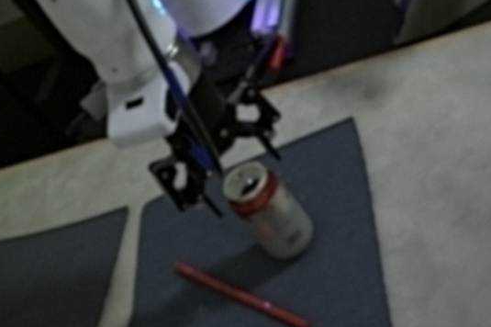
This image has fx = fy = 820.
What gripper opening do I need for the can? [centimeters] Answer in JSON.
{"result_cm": 6.2}

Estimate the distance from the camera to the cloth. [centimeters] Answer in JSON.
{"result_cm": 114.0}

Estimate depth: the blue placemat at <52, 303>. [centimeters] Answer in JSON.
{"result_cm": 114.5}

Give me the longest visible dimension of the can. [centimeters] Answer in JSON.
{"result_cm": 12.5}

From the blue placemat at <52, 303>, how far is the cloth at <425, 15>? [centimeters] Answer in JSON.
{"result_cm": 65.3}

